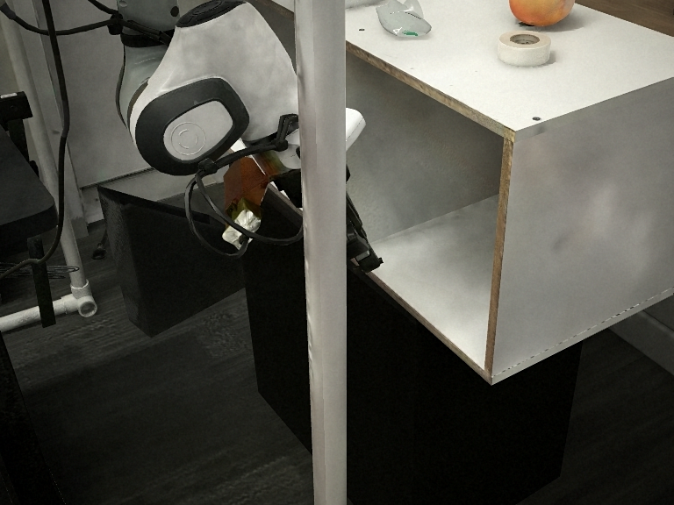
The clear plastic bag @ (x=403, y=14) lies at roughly 3.1 ft from the camera.
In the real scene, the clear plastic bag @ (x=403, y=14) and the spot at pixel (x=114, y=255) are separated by 3.3 ft, point to point.
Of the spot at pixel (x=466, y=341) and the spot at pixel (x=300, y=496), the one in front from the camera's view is the spot at pixel (x=466, y=341).
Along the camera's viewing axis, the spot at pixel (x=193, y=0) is 4.8 ft out.
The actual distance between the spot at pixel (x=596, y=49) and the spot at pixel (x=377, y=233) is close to 1.3 ft.
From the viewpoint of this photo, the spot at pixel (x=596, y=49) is 2.9 ft away.
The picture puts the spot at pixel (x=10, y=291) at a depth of 6.6 ft.
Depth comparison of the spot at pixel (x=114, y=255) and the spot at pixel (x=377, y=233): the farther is the spot at pixel (x=114, y=255).
